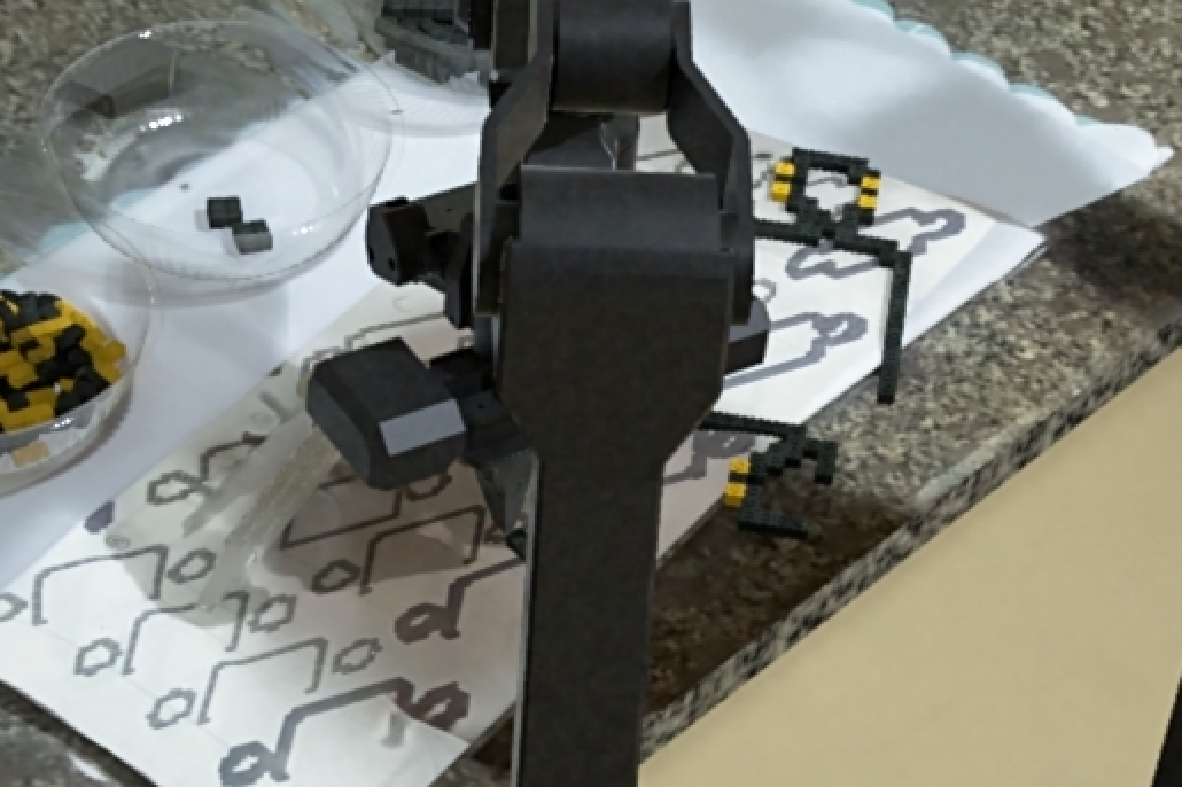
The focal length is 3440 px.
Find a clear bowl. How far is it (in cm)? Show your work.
Location: (173, 143)
Edges: (39, 150), (403, 150)
Span in the image = 403 - 39 = 364 px
True span ≈ 16.4 cm
Distance = focal length · true span / span in the image = 3440 · 16.4 / 364 = 155.0 cm
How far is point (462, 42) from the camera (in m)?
1.689
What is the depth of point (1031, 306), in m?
1.605
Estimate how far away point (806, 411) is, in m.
1.523
